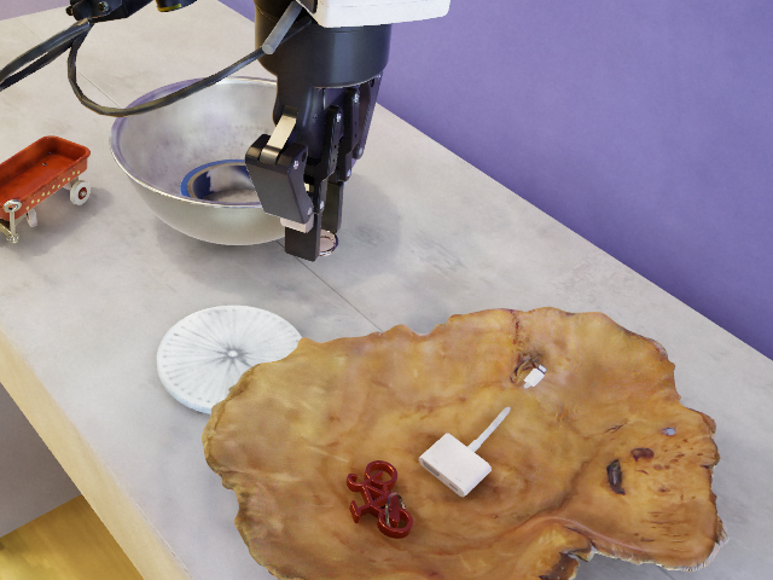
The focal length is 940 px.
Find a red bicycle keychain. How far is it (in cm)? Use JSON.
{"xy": [394, 515], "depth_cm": 54.8}
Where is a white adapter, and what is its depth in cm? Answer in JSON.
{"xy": [459, 479], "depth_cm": 57.5}
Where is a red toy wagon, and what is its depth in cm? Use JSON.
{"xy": [10, 195], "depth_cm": 74.5}
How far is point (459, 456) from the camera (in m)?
0.587
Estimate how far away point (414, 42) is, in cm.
89.9
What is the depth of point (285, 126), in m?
0.504
